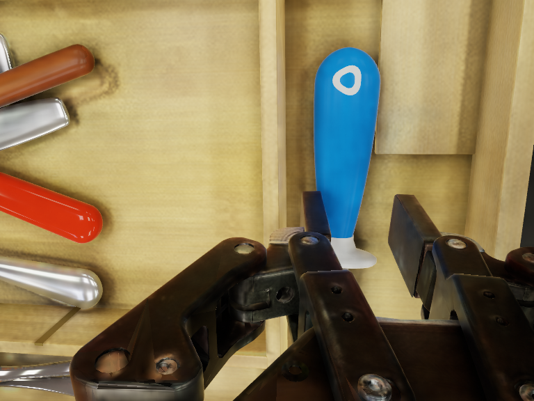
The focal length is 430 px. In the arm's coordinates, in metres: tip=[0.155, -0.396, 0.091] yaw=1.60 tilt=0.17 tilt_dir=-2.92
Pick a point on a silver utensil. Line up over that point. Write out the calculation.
Silver utensil: pixel (32, 278)
Where the gripper would land: (351, 214)
Gap right in the image ≈ -0.143 m
Gap up in the image ≈ -0.042 m
Image right, in the arm's axes = (cos(yaw), sin(yaw)) = (cos(1.60), sin(1.60)) = (-0.029, 1.000)
Image up, in the arm's axes = (-sin(yaw), cos(yaw)) = (-1.000, -0.029)
Move = gap right × image right + gap up × image up = -0.143 × (-0.029, 1.000) + (-0.042) × (-1.000, -0.029) = (0.046, -0.142) m
Goal = tip + move = (0.155, -0.396) + (0.046, -0.142) = (0.201, -0.538) m
Distance to move = √(0.046² + (-0.142)²) = 0.149 m
Lined up to begin with (within 0.02 m)? 0.149 ≥ 0.02, so no
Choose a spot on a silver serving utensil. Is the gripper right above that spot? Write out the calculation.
Silver serving utensil: pixel (23, 120)
Where the gripper would land: (351, 214)
Gap right in the image ≈ -0.139 m
Gap up in the image ≈ 0.032 m
Image right, in the arm's axes = (cos(yaw), sin(yaw)) = (cos(1.60), sin(1.60)) = (-0.029, 1.000)
Image up, in the arm's axes = (-sin(yaw), cos(yaw)) = (-1.000, -0.029)
Move = gap right × image right + gap up × image up = -0.139 × (-0.029, 1.000) + 0.032 × (-1.000, -0.029) = (-0.028, -0.140) m
Goal = tip + move = (0.155, -0.396) + (-0.028, -0.140) = (0.127, -0.536) m
Distance to move = √((-0.028)² + (-0.140)²) = 0.143 m
Lined up (within 0.02 m)? 0.143 ≥ 0.02, so no
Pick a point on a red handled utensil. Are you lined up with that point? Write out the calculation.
Red handled utensil: pixel (67, 212)
Where the gripper would land: (351, 214)
Gap right in the image ≈ -0.121 m
Gap up in the image ≈ -0.007 m
Image right, in the arm's axes = (cos(yaw), sin(yaw)) = (cos(1.60), sin(1.60)) = (-0.029, 1.000)
Image up, in the arm's axes = (-sin(yaw), cos(yaw)) = (-1.000, -0.029)
Move = gap right × image right + gap up × image up = -0.121 × (-0.029, 1.000) + (-0.007) × (-1.000, -0.029) = (0.011, -0.121) m
Goal = tip + move = (0.155, -0.396) + (0.011, -0.121) = (0.166, -0.517) m
Distance to move = √(0.011² + (-0.121)²) = 0.121 m
Lined up (within 0.02 m)? 0.121 ≥ 0.02, so no
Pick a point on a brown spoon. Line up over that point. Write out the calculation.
Brown spoon: pixel (14, 86)
Where the gripper would land: (351, 214)
Gap right in the image ≈ -0.138 m
Gap up in the image ≈ 0.046 m
Image right, in the arm's axes = (cos(yaw), sin(yaw)) = (cos(1.60), sin(1.60)) = (-0.029, 1.000)
Image up, in the arm's axes = (-sin(yaw), cos(yaw)) = (-1.000, -0.029)
Move = gap right × image right + gap up × image up = -0.138 × (-0.029, 1.000) + 0.046 × (-1.000, -0.029) = (-0.042, -0.139) m
Goal = tip + move = (0.155, -0.396) + (-0.042, -0.139) = (0.113, -0.535) m
Distance to move = √((-0.042)² + (-0.139)²) = 0.145 m
Lined up to begin with (within 0.02 m)? 0.145 ≥ 0.02, so no
